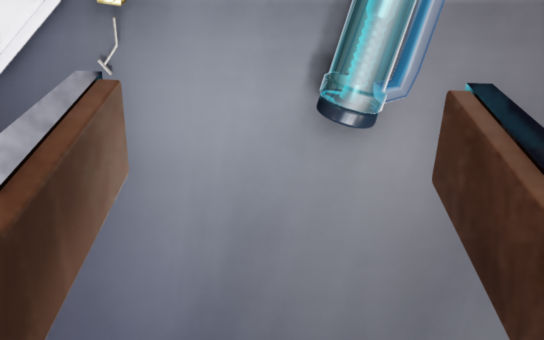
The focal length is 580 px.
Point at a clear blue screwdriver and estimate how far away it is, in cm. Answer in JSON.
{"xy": [354, 91], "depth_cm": 12.1}
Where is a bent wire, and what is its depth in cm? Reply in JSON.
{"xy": [115, 29], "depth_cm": 12.7}
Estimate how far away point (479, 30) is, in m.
0.130
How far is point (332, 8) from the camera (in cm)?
12.8
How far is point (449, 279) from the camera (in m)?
0.161
